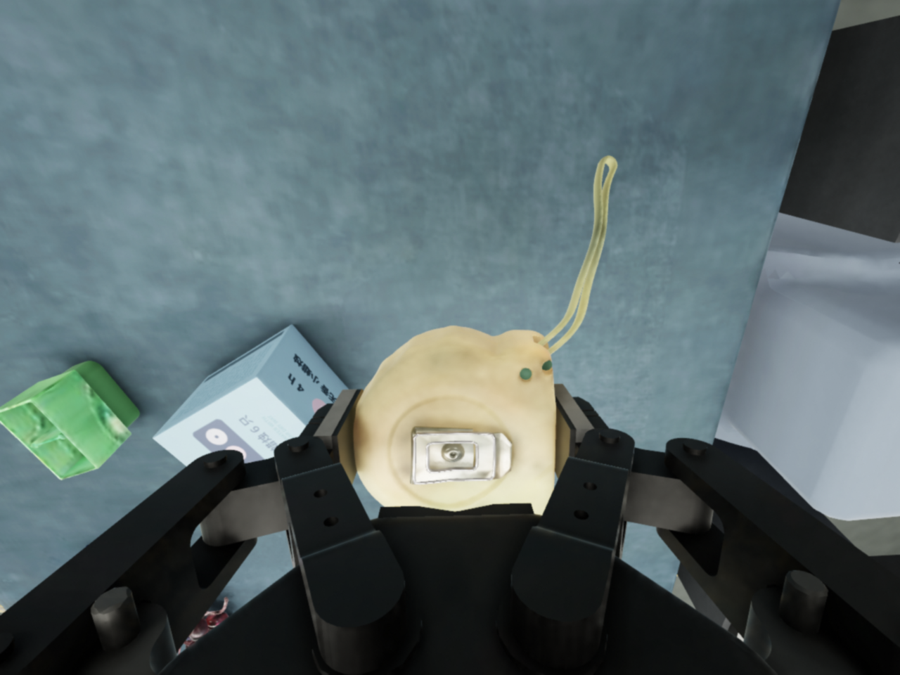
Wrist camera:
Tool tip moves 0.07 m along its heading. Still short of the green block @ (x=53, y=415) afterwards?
yep
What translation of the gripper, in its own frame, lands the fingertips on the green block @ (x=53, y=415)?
left 26 cm, then down 5 cm, then forward 11 cm
